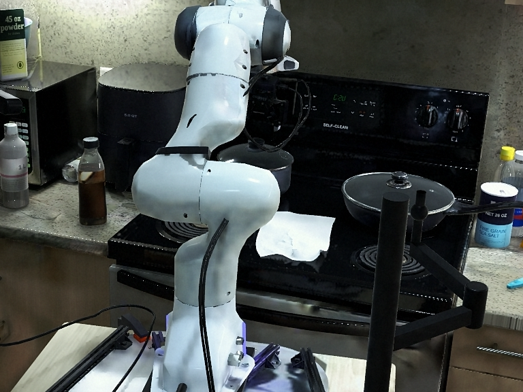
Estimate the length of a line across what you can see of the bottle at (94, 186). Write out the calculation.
Actual span: about 6.5 cm
Edges: (78, 187), (105, 186)
Span in pixels = sqrt((105 - 78)^2 + (187 - 186)^2) = 27 px
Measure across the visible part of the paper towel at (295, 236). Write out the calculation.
Actual span: about 16.5 cm
Edges: (258, 232), (329, 240)
Span in pixels = sqrt((329 - 258)^2 + (240 - 232)^2) = 71 px
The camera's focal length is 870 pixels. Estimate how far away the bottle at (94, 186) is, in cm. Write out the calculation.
Depth = focal length * actual span / span in pixels = 870 * 6.5 / 27 = 209.4 cm
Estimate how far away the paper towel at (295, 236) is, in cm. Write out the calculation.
Depth = focal length * actual span / span in pixels = 870 * 16.5 / 71 = 202.2 cm
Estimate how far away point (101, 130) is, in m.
2.330
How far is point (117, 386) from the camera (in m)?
1.504
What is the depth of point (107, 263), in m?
2.098
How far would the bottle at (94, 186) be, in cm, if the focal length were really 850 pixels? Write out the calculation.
Depth = focal length * actual span / span in pixels = 850 * 6.5 / 27 = 204.6 cm
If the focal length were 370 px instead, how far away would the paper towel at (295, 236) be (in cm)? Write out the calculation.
Depth = focal length * actual span / span in pixels = 370 * 16.5 / 71 = 86.0 cm
